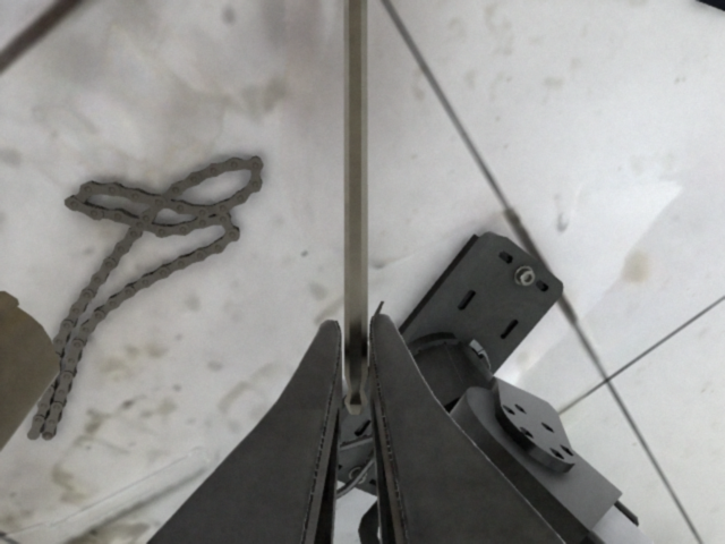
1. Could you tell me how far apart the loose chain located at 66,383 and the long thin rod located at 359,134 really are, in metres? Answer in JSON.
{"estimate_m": 0.258}
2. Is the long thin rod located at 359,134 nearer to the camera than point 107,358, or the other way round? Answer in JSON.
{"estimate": "long thin rod located at 359,134"}
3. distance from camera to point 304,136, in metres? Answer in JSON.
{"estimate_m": 0.247}
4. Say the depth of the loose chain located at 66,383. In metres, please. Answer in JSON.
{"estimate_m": 0.265}
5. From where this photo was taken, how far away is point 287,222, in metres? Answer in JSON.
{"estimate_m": 0.262}
